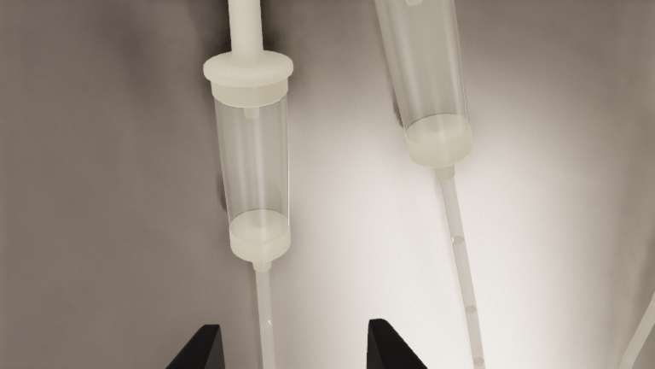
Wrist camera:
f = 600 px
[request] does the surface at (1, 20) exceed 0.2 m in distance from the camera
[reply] No
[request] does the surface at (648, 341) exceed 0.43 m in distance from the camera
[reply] No
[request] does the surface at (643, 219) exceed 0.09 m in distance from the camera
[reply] Yes
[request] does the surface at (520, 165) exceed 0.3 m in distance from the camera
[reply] No
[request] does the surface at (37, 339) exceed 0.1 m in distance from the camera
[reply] Yes
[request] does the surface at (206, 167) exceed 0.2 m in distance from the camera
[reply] No
